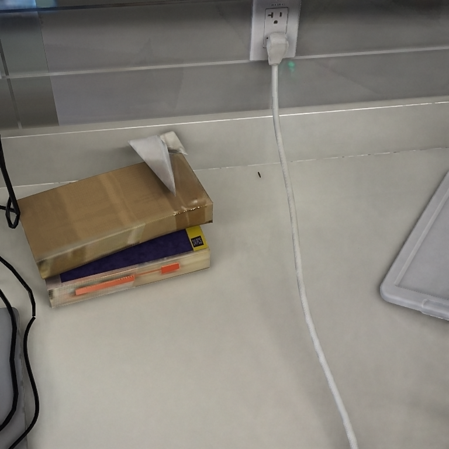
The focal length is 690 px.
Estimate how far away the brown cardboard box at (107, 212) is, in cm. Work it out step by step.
Actual size ≈ 26.7 cm
Opposite edges: (27, 240), (199, 182)
Size in the image = √((199 − 27)² + (240 − 182)²) = 182 px
Distance = focal length × actual size / size in the image = 690 × 26.7 / 182 = 101.2 cm
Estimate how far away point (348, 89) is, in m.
1.135
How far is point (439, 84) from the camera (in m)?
1.161
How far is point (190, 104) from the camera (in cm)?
110.5
